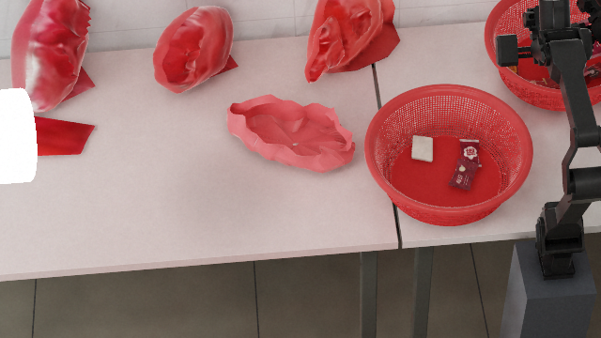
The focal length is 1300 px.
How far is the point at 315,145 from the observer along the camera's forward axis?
2828 mm

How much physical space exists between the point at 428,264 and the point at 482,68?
1.585 ft

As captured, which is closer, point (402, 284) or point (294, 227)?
point (294, 227)

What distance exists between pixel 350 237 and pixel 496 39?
1.651 feet

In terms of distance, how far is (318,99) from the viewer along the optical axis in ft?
9.575

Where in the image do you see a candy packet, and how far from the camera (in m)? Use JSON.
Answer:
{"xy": [470, 153], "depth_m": 2.782}

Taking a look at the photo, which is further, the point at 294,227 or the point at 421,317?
the point at 421,317

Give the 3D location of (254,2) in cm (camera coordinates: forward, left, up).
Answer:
(297.9, 10.5, 38.3)

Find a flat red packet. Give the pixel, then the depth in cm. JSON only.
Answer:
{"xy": [59, 130], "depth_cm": 287.5}

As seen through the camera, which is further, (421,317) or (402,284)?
(402,284)

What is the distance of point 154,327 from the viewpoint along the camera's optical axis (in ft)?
11.318

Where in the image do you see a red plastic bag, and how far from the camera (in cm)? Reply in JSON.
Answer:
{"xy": [342, 41], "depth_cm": 291.1}

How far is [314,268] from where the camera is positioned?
3549mm

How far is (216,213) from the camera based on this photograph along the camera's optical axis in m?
2.728

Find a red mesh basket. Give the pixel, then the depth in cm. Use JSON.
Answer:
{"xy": [504, 136], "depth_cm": 275.4}

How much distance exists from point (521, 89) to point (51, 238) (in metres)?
1.063

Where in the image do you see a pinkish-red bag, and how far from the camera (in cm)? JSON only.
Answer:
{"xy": [258, 128], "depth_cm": 287.1}

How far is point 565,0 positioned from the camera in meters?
2.405

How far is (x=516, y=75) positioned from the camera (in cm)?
278.8

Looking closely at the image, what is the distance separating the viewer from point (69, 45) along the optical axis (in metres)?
2.844

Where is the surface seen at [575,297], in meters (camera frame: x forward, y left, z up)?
(2.579, -0.547, -0.255)

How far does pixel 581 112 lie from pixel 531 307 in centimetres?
49.4
